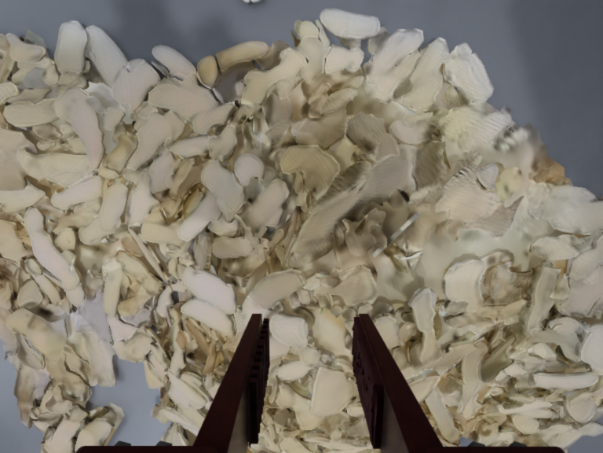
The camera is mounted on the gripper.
### Find the depth of the mushroom slice at x=374, y=229. Tell me briefly.
Estimated at 20 centimeters.

### How far apart, point to point, are pixel x=200, y=279 and the mushroom slice at x=374, y=229? Tell me briefly.
Roughly 12 centimeters.

### camera to pixel x=554, y=89 distance pls
Answer in a sentence.
Its depth is about 28 centimeters.

### Which object lies further away from the lens, pixel x=292, y=373 or pixel x=78, y=68? Tell me briefly.
Looks like pixel x=78, y=68.

### Need depth of pixel x=268, y=106 from the camera. Tell me briefly.
Roughly 25 centimeters from the viewpoint.

### From where this photo was taken, how far away is pixel x=316, y=20? Answer in a sentence.
That's 26 centimeters.

### Is pixel x=200, y=279 set back farther from the camera than pixel x=89, y=384?
nope

### Find the distance between pixel x=292, y=373 and pixel x=89, y=384. Tell me briefly.
About 21 centimeters apart.

